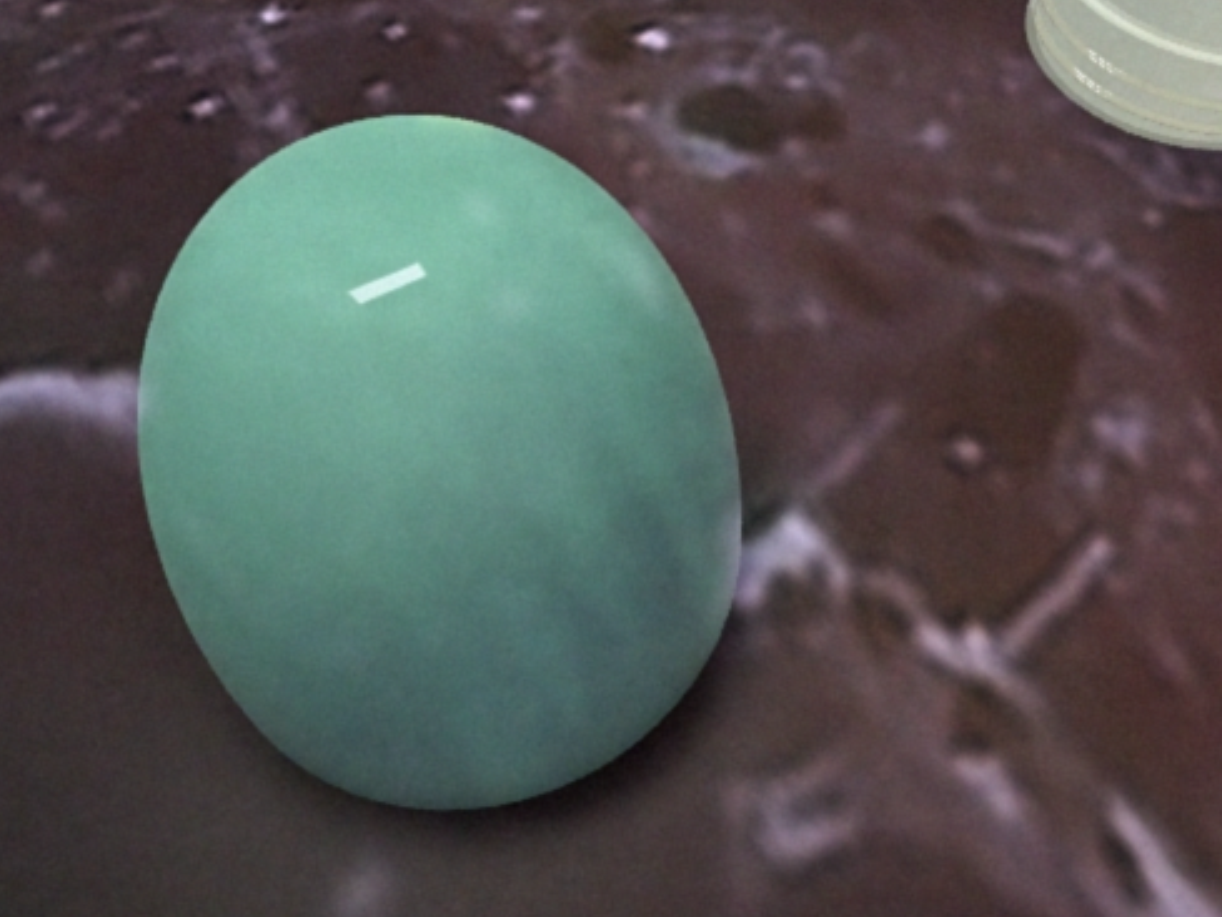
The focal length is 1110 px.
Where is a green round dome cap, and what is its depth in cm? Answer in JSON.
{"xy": [391, 564], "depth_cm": 8.2}
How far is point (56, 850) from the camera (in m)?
0.108
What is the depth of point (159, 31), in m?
0.176
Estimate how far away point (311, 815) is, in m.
0.110
